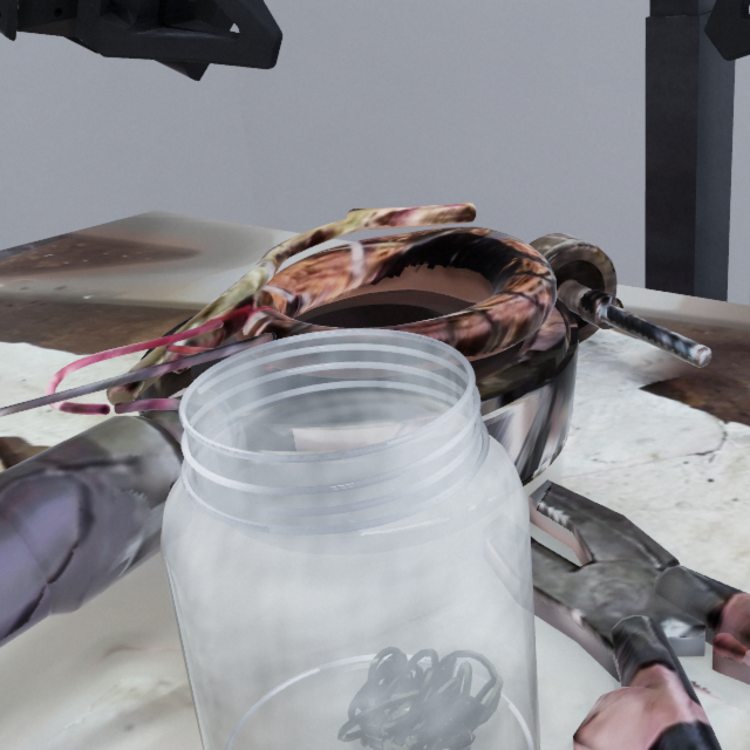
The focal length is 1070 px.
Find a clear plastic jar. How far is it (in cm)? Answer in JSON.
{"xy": [340, 599], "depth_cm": 19.5}
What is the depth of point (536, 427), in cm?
32.1
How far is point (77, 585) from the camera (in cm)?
27.2
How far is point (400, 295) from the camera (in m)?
0.396
